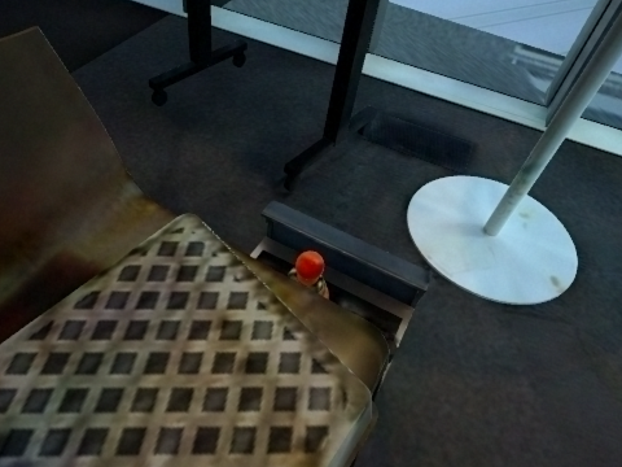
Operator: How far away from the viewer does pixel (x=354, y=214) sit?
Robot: 166cm.
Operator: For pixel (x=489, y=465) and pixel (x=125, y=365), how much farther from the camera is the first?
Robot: 76cm.
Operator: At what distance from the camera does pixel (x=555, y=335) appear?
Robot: 143cm.
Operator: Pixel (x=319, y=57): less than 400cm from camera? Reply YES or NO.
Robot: YES.
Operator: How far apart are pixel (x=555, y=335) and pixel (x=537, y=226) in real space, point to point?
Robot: 45cm.
